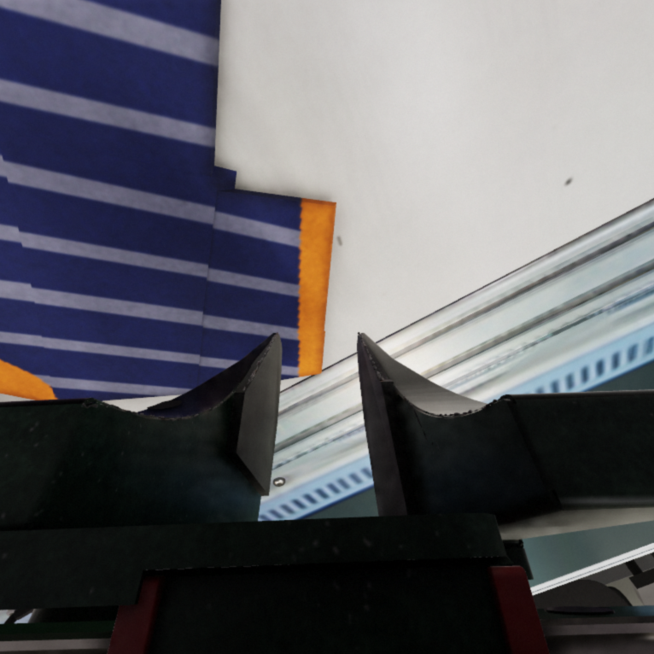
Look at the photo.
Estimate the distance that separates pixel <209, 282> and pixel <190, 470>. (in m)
0.115

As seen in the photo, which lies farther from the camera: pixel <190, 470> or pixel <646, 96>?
pixel <646, 96>

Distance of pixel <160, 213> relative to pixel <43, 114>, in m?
0.046

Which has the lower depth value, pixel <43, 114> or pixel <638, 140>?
pixel <43, 114>

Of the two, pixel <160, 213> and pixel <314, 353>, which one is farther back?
pixel <314, 353>

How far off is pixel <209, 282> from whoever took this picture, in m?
0.161

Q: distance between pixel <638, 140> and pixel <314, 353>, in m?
0.188

